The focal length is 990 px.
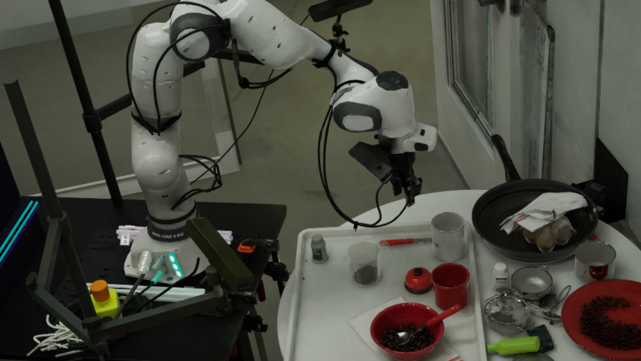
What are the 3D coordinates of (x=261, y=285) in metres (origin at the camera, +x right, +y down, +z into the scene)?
(-0.153, 0.270, 2.557)

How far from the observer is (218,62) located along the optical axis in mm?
3972

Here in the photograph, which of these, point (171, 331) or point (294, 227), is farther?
point (294, 227)

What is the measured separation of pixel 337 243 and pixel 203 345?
505mm

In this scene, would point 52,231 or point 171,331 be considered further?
point 171,331

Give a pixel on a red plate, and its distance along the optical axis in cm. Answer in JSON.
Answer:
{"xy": [572, 303], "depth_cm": 226.2}

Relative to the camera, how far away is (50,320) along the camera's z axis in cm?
232.6

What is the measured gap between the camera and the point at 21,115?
1931mm

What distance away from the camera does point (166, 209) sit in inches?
89.86

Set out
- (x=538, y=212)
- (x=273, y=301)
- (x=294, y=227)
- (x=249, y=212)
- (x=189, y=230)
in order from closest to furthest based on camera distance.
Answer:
(x=189, y=230) < (x=538, y=212) < (x=249, y=212) < (x=273, y=301) < (x=294, y=227)

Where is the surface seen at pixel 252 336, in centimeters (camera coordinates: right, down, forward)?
(-23.3, 53.4, 338.3)

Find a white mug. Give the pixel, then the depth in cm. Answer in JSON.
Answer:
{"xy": [444, 242], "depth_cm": 242.0}

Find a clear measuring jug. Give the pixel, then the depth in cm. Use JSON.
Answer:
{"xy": [360, 263], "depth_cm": 236.3}

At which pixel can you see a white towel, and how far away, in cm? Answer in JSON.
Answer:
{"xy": [539, 211], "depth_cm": 243.9}

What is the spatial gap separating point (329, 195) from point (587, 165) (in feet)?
3.461

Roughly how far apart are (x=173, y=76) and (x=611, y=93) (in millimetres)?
1231

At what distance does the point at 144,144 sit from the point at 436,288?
2.441ft

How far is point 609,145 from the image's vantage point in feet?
9.037

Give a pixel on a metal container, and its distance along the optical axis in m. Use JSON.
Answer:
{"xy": [538, 287], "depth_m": 2.337}

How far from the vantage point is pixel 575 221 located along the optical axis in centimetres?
252.7

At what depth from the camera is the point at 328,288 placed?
95.58 inches

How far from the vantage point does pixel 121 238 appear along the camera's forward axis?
2.560 m
